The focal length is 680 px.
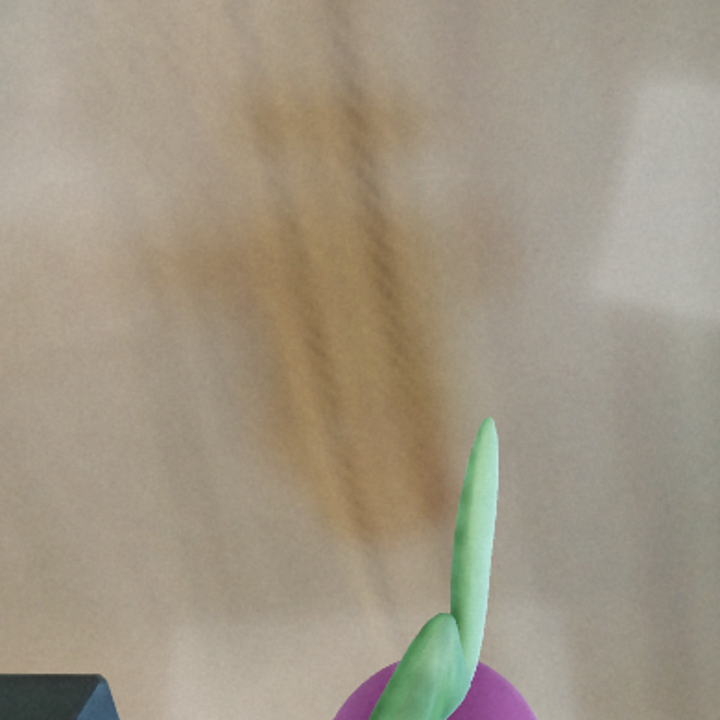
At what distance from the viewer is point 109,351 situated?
164 mm

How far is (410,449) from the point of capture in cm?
17.5

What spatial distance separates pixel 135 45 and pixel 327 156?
4.4 cm

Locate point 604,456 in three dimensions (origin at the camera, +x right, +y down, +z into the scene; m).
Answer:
(0.065, 0.026, 0.177)

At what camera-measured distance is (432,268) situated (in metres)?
0.159

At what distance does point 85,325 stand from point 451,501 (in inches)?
3.94

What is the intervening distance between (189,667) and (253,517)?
5.3cm

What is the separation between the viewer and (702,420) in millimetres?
174

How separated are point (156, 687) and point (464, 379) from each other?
4.95 inches

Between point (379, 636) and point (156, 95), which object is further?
point (379, 636)

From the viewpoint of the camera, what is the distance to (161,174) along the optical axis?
0.151 meters

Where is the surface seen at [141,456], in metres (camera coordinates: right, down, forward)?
(-0.054, 0.024, 0.173)

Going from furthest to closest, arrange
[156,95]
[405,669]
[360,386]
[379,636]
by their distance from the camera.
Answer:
[379,636] → [360,386] → [156,95] → [405,669]

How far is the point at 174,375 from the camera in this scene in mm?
166

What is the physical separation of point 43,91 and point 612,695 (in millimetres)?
222

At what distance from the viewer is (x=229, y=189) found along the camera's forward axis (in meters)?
0.152

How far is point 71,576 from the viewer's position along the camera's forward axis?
0.605 feet

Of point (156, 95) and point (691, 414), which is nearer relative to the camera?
point (156, 95)

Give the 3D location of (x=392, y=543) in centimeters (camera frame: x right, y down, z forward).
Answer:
(0.9, 5.0, 18.4)

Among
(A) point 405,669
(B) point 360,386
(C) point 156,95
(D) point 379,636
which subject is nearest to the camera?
(A) point 405,669

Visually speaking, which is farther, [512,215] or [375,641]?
[375,641]

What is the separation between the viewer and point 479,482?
9.8 centimetres

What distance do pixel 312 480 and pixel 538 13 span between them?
12.0cm
